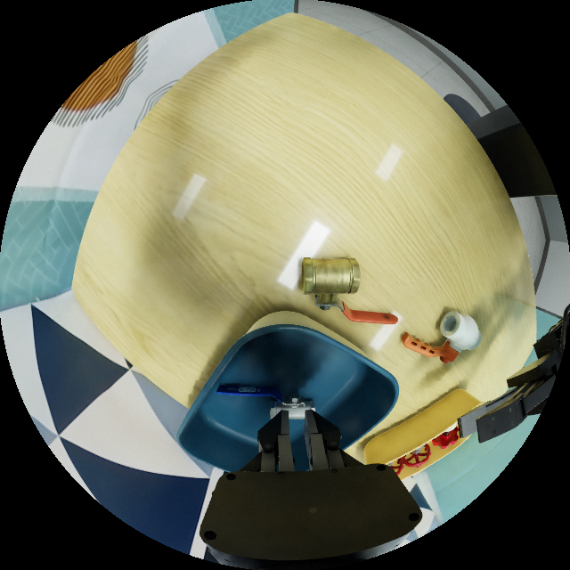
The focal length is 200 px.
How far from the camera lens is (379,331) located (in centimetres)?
19.7

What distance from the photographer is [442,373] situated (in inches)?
8.51

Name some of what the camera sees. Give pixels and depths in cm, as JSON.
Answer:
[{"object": "small silver ball valve", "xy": [294, 410], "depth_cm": 19.4}, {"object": "white plastic ball valve", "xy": [460, 326], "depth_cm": 15.8}, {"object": "brass ball valve", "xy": [338, 280], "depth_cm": 15.3}]

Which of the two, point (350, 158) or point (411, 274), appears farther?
point (411, 274)

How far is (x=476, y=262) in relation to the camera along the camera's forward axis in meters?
0.179

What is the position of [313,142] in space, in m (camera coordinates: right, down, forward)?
(0.027, -0.138, 0.156)

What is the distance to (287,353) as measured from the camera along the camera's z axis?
19.9cm

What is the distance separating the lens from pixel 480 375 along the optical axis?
226 millimetres

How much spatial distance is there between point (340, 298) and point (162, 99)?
33.0 centimetres

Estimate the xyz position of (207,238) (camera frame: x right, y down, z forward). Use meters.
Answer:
(-0.075, -0.045, 0.176)

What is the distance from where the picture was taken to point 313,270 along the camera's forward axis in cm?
15.4

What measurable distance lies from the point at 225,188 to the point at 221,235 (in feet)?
0.151

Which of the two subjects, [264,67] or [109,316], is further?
[109,316]

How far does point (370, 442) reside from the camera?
0.764 feet

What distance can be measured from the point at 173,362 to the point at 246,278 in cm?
14.8

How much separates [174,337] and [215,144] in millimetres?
214

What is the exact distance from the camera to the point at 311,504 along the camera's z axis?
0.040 metres

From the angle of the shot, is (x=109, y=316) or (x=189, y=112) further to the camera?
(x=109, y=316)
